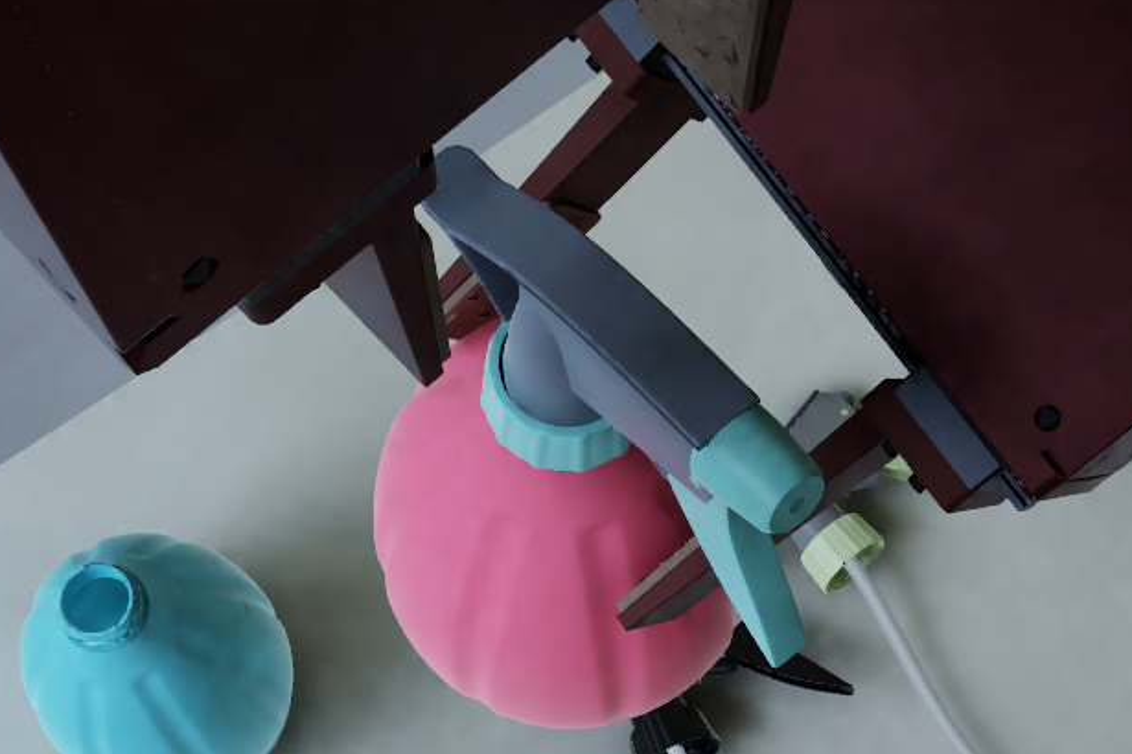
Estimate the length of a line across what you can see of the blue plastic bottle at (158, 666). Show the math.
True size ≈ 9.5 cm
Edges: (20, 666), (292, 666)
Size in the image = 292 - 20 = 272 px
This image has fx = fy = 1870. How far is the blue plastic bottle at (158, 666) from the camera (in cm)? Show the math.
Distance = focal length × true size / size in the image = 1870 × 9.5 / 272 = 65.3 cm
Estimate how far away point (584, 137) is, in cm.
36.2
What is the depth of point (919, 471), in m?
0.329
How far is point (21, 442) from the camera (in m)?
1.171
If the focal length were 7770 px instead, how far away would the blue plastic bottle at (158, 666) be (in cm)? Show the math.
Distance = focal length × true size / size in the image = 7770 × 9.5 / 272 = 271.4 cm
